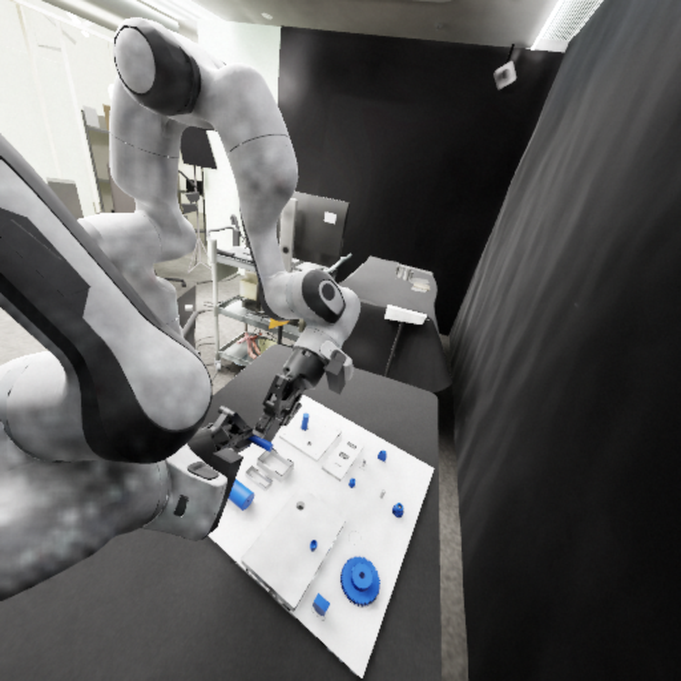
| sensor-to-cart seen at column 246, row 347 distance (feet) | 7.1 |
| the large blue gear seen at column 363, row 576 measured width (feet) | 0.2 |
